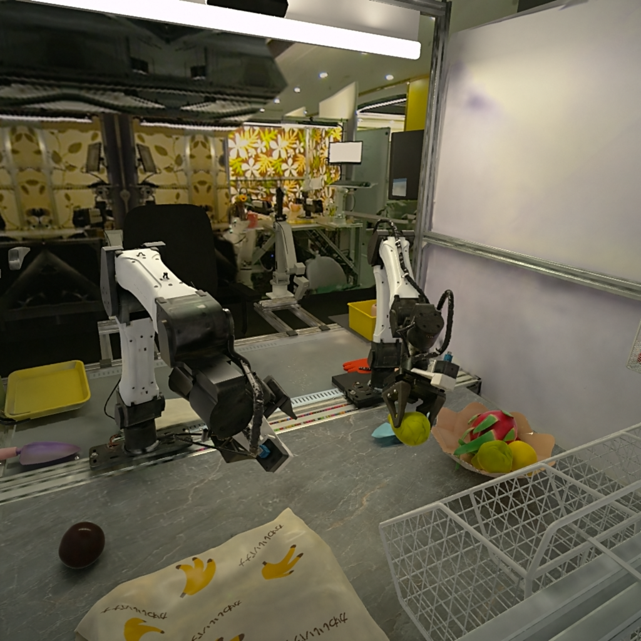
Relative to the camera, the green pear located at (502, 457) sits at a depth of 845 millimeters.
From where the picture was taken, the purple scoop located at (29, 452) is about 909 millimeters away.
In this photo, of the white wire rack located at (606, 500) and the dark purple mangosteen located at (85, 546), the more distant one is the dark purple mangosteen.
The z-distance from the camera to the yellow-green pear located at (413, 422) is 780 millimeters.
Of the yellow tray located at (51, 388) and pixel (113, 253), the one nearer the lens is pixel (113, 253).
Between pixel (370, 568) and pixel (372, 259), the more distant from the lens is pixel (372, 259).
